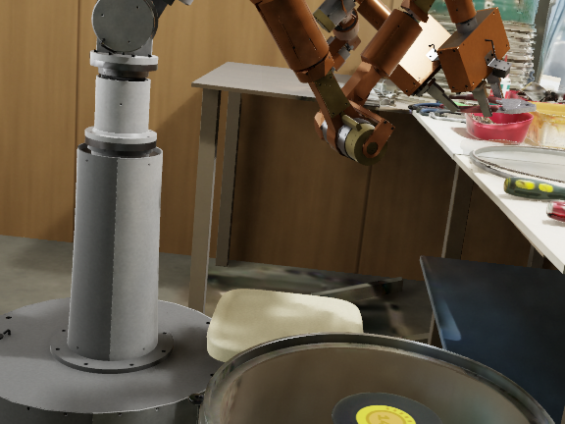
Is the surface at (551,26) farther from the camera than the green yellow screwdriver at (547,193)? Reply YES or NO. YES
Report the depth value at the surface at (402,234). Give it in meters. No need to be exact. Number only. 3.1
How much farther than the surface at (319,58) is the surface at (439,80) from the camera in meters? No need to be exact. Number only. 1.1
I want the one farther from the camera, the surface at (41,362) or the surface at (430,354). surface at (41,362)
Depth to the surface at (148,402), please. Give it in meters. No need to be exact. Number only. 1.4
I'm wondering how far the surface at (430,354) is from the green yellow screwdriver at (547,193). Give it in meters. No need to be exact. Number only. 0.4
